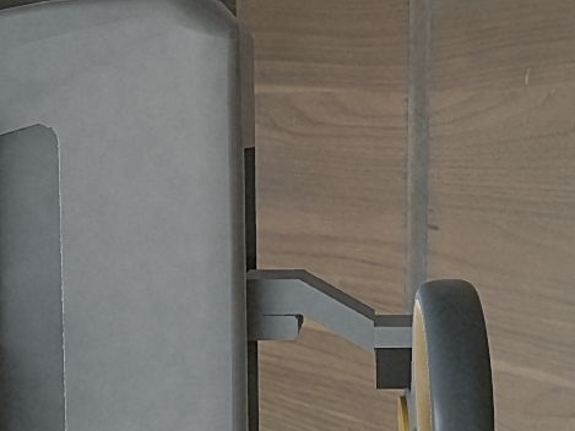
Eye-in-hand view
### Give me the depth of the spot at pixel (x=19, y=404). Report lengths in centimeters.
28.4 cm, roughly.

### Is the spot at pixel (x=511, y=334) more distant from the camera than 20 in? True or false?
True.

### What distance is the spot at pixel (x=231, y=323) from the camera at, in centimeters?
I'd estimate 27.8 cm.

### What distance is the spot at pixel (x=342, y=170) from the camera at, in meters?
Somewhere near 0.906 m.

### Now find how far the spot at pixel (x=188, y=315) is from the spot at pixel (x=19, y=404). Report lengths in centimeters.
I get 4.3 cm.

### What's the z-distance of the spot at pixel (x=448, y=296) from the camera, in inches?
About 8.3 in from the camera.

